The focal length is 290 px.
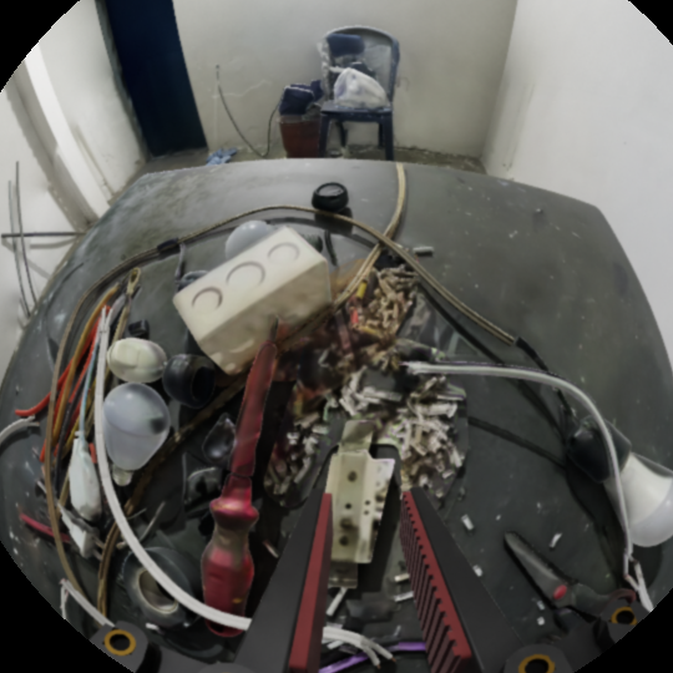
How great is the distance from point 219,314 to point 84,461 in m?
0.184

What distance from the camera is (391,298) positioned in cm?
22.9

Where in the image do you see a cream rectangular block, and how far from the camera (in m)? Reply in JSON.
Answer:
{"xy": [362, 482], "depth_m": 0.151}

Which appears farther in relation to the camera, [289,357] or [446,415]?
[289,357]

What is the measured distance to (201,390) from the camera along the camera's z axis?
0.653 ft

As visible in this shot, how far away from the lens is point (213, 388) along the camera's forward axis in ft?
0.668

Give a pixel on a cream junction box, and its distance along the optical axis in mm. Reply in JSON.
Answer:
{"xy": [239, 323], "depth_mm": 170}

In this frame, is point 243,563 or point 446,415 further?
point 446,415

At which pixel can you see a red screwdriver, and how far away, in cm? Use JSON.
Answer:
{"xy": [233, 555], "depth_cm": 12.2}

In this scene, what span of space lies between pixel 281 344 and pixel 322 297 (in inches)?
1.85

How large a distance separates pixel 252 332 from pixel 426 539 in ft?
0.516

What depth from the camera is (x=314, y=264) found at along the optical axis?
0.182 meters

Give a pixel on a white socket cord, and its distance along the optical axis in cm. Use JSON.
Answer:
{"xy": [87, 490], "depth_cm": 14.8}

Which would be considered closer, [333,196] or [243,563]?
[243,563]

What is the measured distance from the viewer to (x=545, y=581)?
0.110 meters

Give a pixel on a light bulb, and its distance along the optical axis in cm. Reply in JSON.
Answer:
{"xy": [146, 425], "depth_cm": 15.5}

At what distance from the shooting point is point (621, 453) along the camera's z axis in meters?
0.116

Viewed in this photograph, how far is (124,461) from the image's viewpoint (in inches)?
5.95

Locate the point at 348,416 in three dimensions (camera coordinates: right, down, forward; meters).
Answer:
(0.008, 0.054, 0.190)

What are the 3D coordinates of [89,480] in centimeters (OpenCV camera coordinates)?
(-20.1, 12.0, 15.3)

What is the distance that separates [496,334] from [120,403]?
270mm

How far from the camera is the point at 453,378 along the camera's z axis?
7.74 inches
